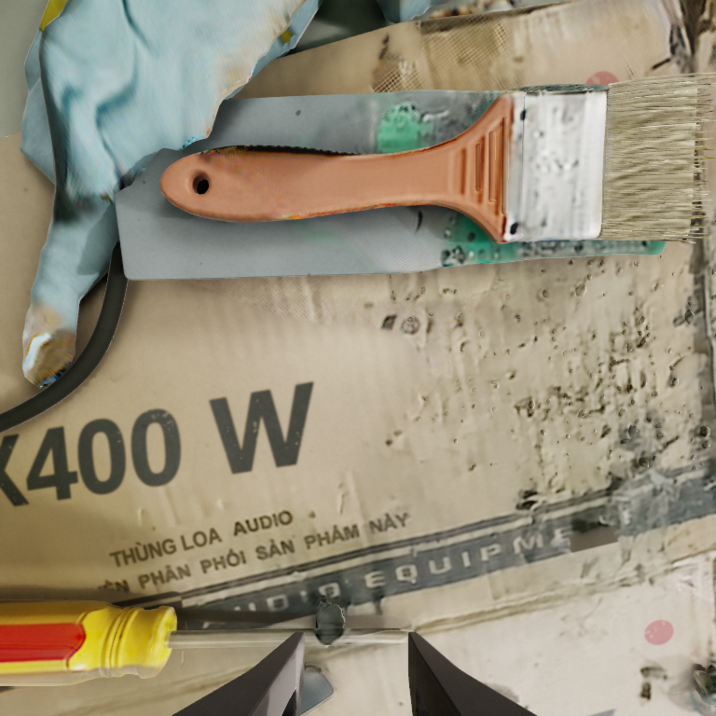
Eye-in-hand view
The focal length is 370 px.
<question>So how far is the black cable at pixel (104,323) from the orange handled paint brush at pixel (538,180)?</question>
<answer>Roughly 147mm.</answer>
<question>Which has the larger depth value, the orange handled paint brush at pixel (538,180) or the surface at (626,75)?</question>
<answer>The surface at (626,75).</answer>
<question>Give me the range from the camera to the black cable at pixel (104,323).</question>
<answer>Roughly 129mm.</answer>
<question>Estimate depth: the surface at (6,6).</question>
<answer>Roughly 128mm.</answer>
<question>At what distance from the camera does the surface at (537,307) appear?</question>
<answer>Roughly 137mm.</answer>
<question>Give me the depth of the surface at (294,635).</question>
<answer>Roughly 109mm.</answer>
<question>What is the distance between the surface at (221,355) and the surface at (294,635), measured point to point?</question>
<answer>Roughly 95mm.</answer>
